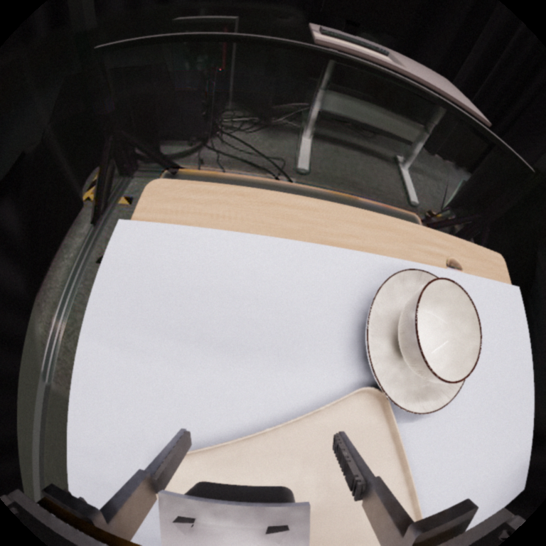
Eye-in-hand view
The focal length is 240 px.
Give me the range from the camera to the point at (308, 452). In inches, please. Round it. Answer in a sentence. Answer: The camera sees the point at (308, 452) at a depth of 8 inches.
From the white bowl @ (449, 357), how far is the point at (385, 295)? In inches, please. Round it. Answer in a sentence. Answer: As the crow flies, the white bowl @ (449, 357) to the point at (385, 295) is 5 inches.
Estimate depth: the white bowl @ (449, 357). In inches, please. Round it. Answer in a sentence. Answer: The camera is separated from the white bowl @ (449, 357) by 9 inches.
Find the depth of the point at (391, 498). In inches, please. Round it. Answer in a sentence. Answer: In this image, the depth of the point at (391, 498) is roughly 2 inches.
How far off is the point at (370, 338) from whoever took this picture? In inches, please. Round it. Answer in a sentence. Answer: The camera is separated from the point at (370, 338) by 9 inches.
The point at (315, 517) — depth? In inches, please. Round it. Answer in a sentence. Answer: The depth of the point at (315, 517) is 7 inches.
